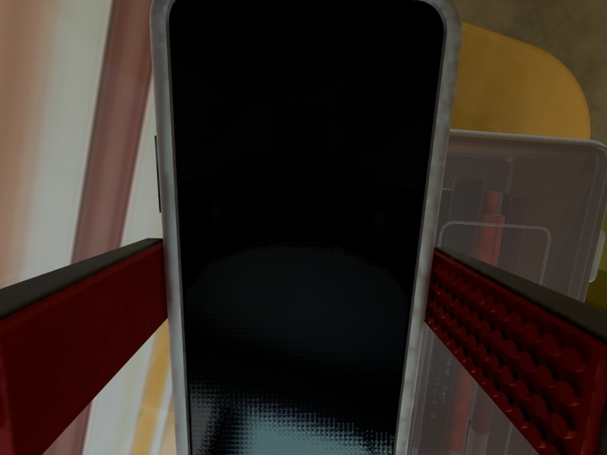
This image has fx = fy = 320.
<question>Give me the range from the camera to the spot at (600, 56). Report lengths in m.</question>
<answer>Approximately 0.872 metres.</answer>
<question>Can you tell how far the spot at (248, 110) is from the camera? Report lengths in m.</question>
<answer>0.079 metres or so.</answer>
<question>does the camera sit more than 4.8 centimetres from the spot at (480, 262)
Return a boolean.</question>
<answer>true</answer>
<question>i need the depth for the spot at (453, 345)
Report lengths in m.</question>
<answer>Roughly 0.077 metres.</answer>
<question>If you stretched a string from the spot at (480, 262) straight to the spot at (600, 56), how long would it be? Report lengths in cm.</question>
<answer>Best guess: 119.0 centimetres.</answer>
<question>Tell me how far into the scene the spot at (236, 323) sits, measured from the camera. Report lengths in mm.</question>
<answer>It's 91 millimetres away.</answer>
